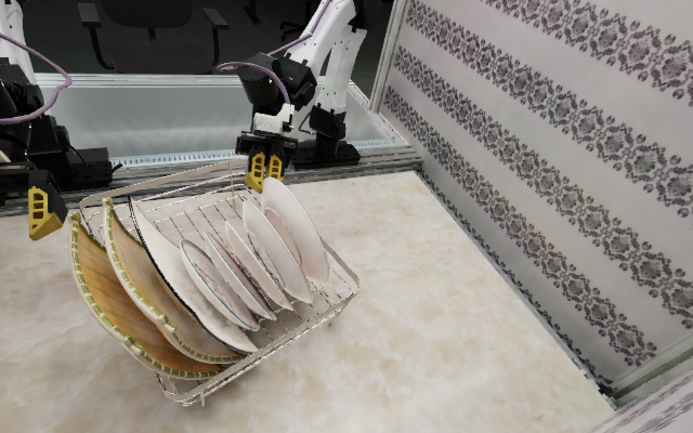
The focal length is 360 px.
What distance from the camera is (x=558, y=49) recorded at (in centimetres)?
70.2

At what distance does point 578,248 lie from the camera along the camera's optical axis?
0.72 m

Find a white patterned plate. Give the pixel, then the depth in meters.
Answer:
(260, 234), 0.536 meters

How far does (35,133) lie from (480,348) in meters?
0.90

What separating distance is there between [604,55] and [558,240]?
0.35 meters

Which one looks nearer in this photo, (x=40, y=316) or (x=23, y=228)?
(x=40, y=316)

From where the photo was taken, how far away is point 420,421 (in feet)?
1.84

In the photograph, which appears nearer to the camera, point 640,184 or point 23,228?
point 640,184

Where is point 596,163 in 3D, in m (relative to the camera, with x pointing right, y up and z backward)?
(0.459, 0.097, -0.671)

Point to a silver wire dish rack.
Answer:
[206,385]

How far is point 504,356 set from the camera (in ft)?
2.20

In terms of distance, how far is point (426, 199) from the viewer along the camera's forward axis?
38.56 inches

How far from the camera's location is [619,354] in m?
0.68

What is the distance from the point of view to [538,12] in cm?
72.6

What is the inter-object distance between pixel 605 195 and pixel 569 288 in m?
0.21

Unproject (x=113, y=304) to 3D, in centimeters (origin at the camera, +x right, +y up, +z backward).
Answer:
(-27.3, -10.3, -42.6)

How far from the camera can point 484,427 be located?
1.879 ft

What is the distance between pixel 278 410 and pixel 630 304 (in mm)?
632

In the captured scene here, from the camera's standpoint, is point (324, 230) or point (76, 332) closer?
point (76, 332)
